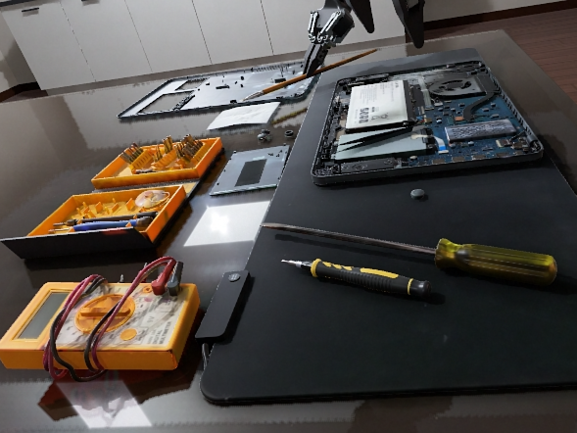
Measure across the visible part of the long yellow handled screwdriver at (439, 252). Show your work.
Physical size ~ 25.9 cm
Opposite edges: (262, 223), (556, 272)
Size in the image = sqrt((556 - 262)**2 + (272 - 223)**2) = 298 px
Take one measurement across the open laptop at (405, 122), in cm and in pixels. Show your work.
Physical size ~ 25.5 cm
Opposite edges: (322, 132), (518, 110)
Size in the image = sqrt((518 - 322)**2 + (132 - 110)**2) = 197 px
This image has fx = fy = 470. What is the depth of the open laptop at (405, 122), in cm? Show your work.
Distance = focal length * physical size / size in the image = 470 * 25.5 / 197 = 60.8 cm
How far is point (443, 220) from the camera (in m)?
0.427
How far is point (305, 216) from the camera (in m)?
0.472
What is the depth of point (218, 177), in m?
0.592
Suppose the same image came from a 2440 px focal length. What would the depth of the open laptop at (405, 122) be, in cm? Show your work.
Distance = focal length * physical size / size in the image = 2440 * 25.5 / 197 = 315.8 cm
